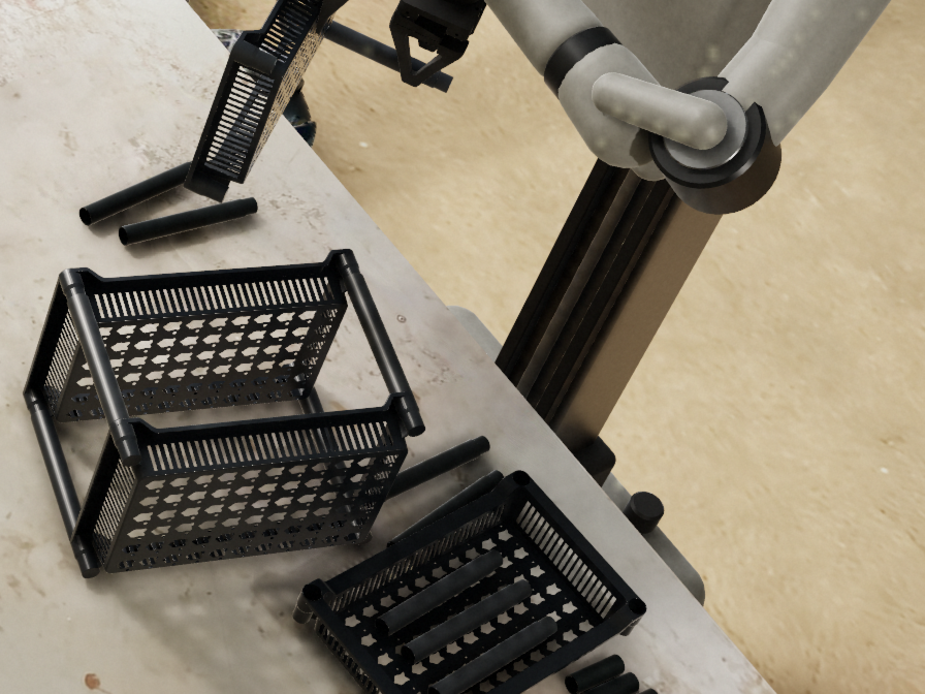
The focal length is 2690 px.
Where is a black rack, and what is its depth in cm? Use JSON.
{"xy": [139, 434], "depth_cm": 205.6}
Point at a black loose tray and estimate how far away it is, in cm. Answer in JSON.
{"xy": [525, 490], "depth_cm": 228.4}
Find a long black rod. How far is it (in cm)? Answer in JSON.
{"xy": [440, 462], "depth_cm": 230.9}
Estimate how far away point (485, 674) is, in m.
2.180
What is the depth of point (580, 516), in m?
2.340
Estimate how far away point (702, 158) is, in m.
1.954
